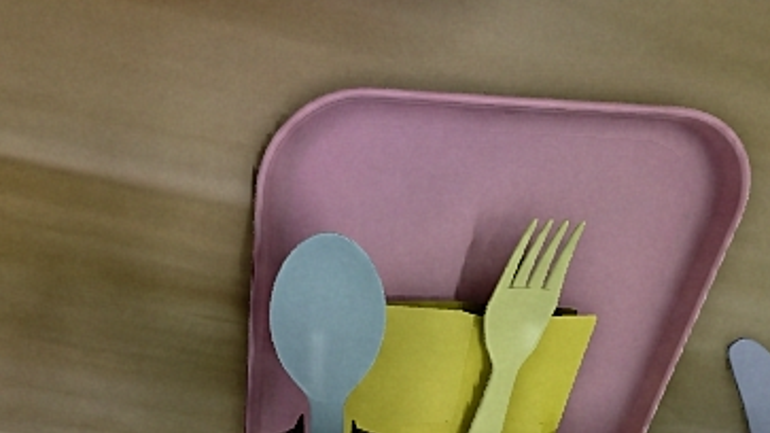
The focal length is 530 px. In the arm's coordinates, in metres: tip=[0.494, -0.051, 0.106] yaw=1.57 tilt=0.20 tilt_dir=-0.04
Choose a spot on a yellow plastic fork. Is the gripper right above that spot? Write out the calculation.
Yellow plastic fork: pixel (516, 330)
Going straight down, the gripper lands at: (327, 347)
Offset right in the image: about 0.070 m
Offset up in the image: about 0.020 m
Image right, in the arm's axes = (cos(yaw), sin(yaw)) = (cos(1.57), sin(1.57)) = (0.001, 1.000)
Image up, in the arm's axes = (-sin(yaw), cos(yaw)) = (-1.000, 0.001)
Move = offset right * image right + offset up * image up = 0.070 * (0.001, 1.000) + 0.020 * (-1.000, 0.001) = (-0.020, 0.070) m
Target = tip + move = (0.494, -0.051) + (-0.020, 0.070) = (0.474, 0.019) m
Distance to move = sqrt((-0.020)^2 + 0.070^2) = 0.073 m
Lined up (within 0.02 m)? 0.073 >= 0.02, so no
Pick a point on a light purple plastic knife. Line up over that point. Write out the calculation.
Light purple plastic knife: pixel (764, 404)
Going straight down, the gripper lands at: (327, 347)
Offset right in the image: about 0.195 m
Offset up in the image: about -0.029 m
Image right, in the arm's axes = (cos(yaw), sin(yaw)) = (cos(1.57), sin(1.57)) = (0.001, 1.000)
Image up, in the arm's axes = (-sin(yaw), cos(yaw)) = (-1.000, 0.001)
Move = offset right * image right + offset up * image up = 0.195 * (0.001, 1.000) + (-0.029) * (-1.000, 0.001) = (0.029, 0.195) m
Target = tip + move = (0.494, -0.051) + (0.029, 0.195) = (0.523, 0.144) m
Distance to move = sqrt(0.029^2 + 0.195^2) = 0.197 m
Already lined up (within 0.02 m)? 0.197 >= 0.02, so no
